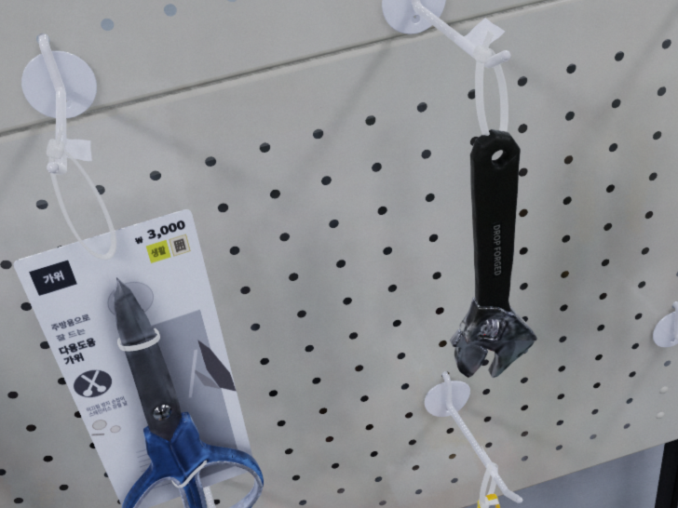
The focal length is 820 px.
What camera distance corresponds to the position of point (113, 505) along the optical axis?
54.7 centimetres

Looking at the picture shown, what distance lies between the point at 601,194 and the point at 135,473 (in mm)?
318

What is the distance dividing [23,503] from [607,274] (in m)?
0.410

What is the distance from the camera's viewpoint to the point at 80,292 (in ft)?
1.154

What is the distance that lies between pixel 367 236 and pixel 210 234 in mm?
91

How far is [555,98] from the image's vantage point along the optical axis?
0.458m

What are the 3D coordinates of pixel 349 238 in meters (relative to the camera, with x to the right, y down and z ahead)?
(0.006, -0.009, 0.474)

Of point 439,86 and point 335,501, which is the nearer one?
point 439,86

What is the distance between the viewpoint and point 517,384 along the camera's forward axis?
584mm

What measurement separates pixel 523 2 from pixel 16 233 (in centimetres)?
28.5

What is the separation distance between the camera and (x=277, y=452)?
0.559m

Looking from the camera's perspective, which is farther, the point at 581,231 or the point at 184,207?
the point at 581,231

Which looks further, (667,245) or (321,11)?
(667,245)

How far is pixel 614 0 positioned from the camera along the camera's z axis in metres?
0.434

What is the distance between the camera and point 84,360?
14.63 inches

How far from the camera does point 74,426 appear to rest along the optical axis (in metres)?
0.499

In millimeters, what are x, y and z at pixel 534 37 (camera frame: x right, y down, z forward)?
(103, -114, 433)
